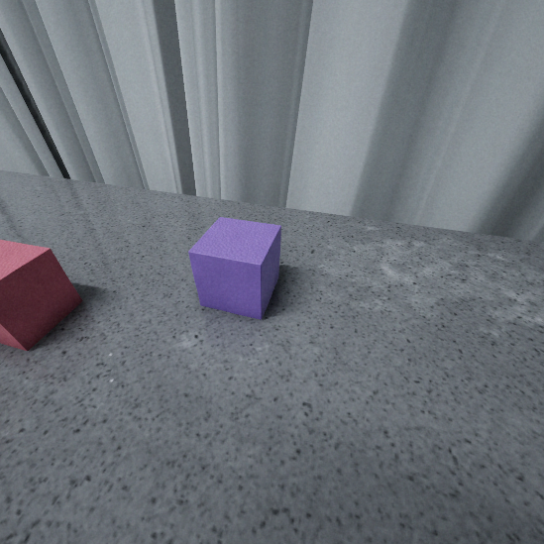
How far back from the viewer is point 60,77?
16.55 inches

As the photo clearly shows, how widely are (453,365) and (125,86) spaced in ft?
1.687

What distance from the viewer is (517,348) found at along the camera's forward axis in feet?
0.720

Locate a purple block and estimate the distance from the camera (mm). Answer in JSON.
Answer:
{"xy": [244, 258], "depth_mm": 202}

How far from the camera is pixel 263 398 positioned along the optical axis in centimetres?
17.8

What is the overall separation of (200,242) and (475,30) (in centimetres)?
33.7

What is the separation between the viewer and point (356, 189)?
378 millimetres

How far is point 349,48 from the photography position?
0.300 metres

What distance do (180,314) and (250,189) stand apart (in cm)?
26.9

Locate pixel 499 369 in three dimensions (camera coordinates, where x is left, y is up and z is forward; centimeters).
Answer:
(-16.6, -7.3, 20.4)

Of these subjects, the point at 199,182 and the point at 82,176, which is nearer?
the point at 199,182

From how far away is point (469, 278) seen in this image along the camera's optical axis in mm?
287

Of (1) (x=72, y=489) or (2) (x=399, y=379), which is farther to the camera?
(2) (x=399, y=379)

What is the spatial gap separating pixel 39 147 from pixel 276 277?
1.845ft

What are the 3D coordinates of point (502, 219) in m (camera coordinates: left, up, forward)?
(-0.295, 0.065, 0.370)

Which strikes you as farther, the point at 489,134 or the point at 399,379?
the point at 489,134

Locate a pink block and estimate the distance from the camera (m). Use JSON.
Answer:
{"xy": [17, 296], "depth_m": 0.187}

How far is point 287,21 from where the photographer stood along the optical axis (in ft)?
1.052

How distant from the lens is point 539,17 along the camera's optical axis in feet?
0.856
